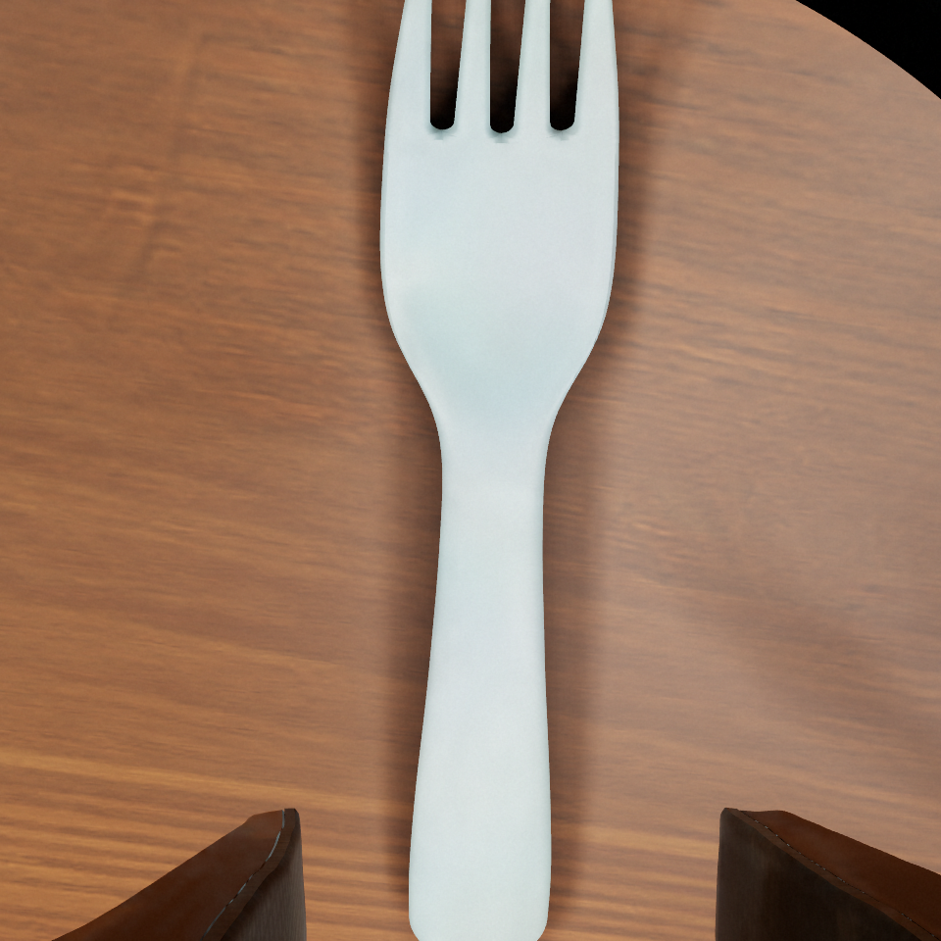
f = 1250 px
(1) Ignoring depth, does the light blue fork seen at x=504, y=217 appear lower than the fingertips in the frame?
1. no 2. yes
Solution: 1. no
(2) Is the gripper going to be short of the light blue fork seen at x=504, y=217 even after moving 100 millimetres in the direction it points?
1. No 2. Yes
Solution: 1. No
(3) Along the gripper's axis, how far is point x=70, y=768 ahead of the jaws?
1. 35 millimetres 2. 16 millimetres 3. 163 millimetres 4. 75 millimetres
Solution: 4. 75 millimetres
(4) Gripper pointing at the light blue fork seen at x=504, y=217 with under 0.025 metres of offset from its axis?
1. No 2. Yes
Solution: 1. No
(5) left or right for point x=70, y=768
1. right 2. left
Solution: 2. left
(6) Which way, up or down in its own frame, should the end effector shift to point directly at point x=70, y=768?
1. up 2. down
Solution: 2. down
